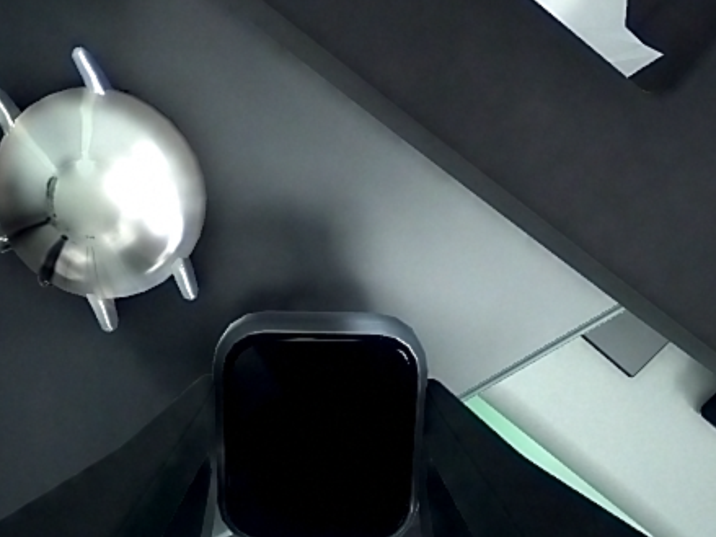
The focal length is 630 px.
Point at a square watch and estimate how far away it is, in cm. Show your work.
Location: (322, 467)
Opposite edges: (215, 427), (422, 431)
Apparent size = √((422 - 215)² + (431 - 427)²) = 207 px
Physical size ≈ 3.6 cm
Depth = focal length · physical size / apparent size = 630 · 3.6 / 207 = 11.0 cm
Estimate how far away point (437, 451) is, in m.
0.097
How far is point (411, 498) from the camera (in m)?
0.112
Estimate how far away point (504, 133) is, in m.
0.084
